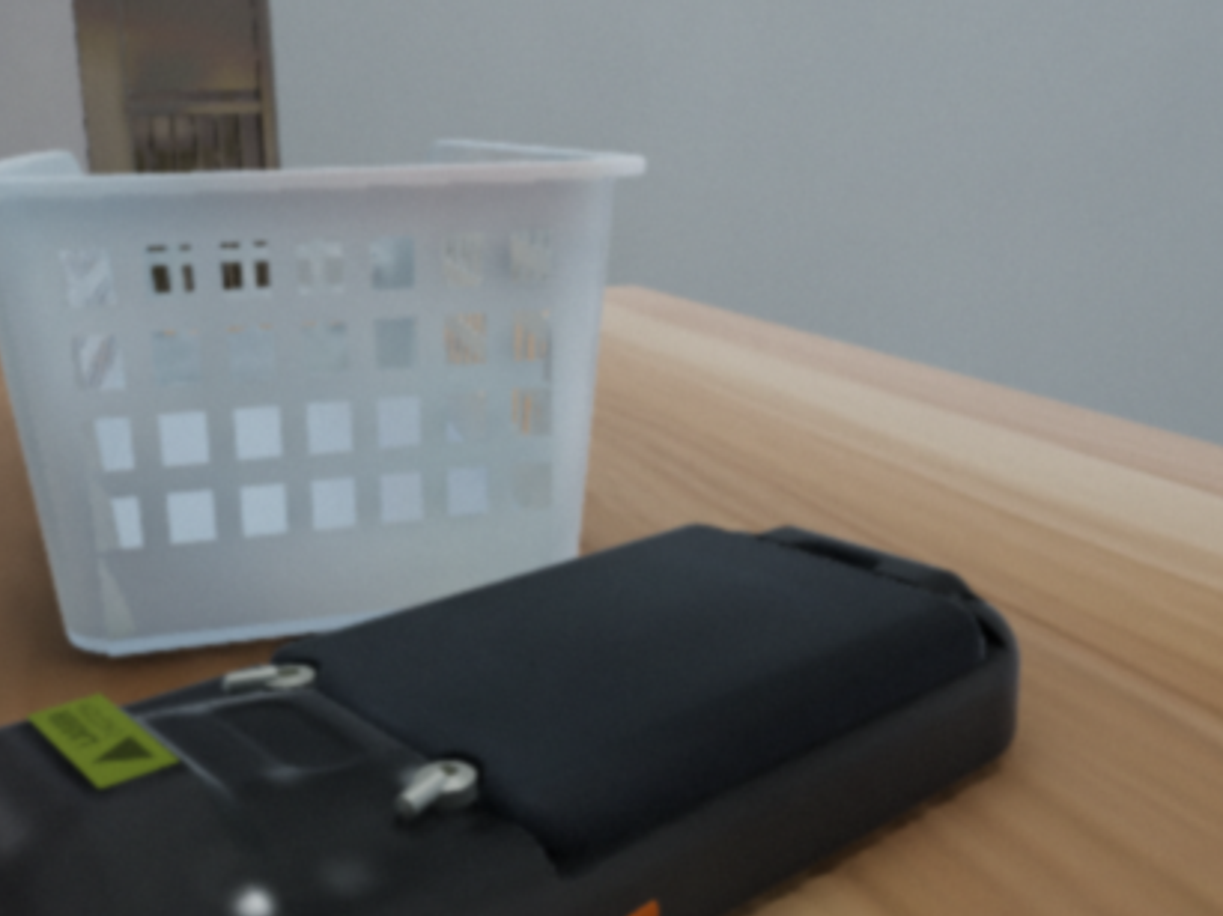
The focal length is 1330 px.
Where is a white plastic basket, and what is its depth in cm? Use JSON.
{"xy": [180, 529], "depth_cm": 31.0}
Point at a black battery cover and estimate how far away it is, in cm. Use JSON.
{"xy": [621, 631], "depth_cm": 18.7}
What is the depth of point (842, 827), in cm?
17.0
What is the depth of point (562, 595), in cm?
20.2
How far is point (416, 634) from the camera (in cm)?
18.8
